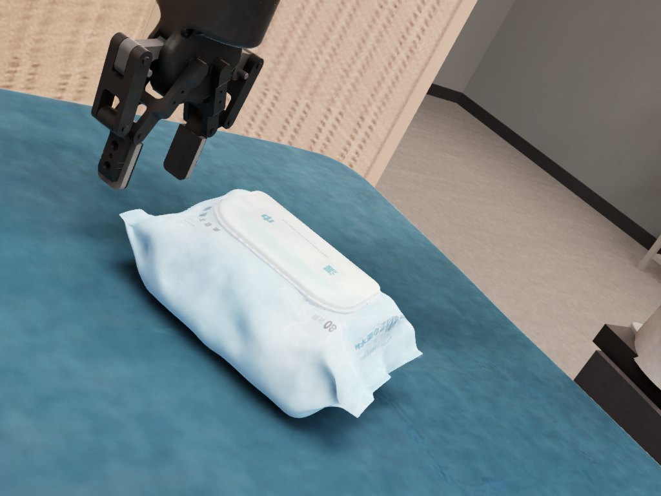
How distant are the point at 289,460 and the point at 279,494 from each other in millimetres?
29

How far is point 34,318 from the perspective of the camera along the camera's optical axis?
0.458m

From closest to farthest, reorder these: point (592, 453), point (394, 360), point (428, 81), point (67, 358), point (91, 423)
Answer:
point (91, 423)
point (67, 358)
point (394, 360)
point (592, 453)
point (428, 81)

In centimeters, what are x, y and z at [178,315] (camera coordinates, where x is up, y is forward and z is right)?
(-4.2, 50.4, -9.6)

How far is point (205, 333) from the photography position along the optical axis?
493mm

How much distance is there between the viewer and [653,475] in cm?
64.4

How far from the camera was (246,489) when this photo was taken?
1.378ft

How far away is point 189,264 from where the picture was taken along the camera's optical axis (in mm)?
497

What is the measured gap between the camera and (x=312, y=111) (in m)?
1.280

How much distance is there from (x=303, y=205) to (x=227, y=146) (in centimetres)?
10.7

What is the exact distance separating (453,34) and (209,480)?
1065 mm

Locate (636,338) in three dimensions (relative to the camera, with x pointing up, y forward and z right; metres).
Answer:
(-0.093, 0.829, 0.317)

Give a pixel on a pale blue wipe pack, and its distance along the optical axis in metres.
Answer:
(249, 288), 0.479 metres

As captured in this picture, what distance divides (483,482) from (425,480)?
5.0 cm

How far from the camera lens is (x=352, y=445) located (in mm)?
494

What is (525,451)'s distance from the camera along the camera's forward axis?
58.4cm

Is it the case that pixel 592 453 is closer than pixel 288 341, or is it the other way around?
pixel 288 341

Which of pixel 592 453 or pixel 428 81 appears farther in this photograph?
pixel 428 81
